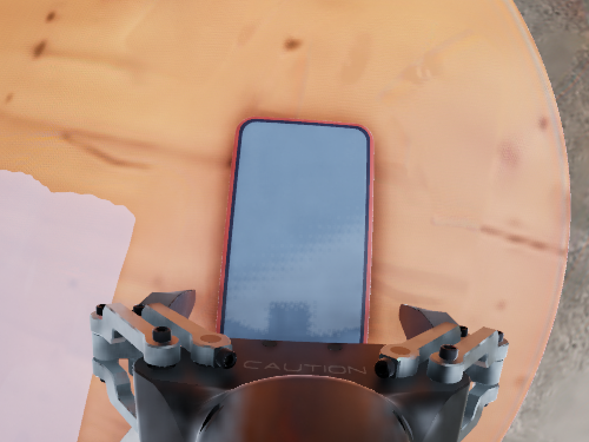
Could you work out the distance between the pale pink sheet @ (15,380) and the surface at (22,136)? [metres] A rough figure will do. 0.15 m
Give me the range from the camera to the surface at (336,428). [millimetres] 71 mm
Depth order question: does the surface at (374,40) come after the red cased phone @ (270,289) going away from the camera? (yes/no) yes
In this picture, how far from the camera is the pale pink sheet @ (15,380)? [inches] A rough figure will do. 9 in
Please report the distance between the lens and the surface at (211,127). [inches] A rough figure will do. 10 in
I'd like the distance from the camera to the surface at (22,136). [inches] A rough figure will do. 10 in
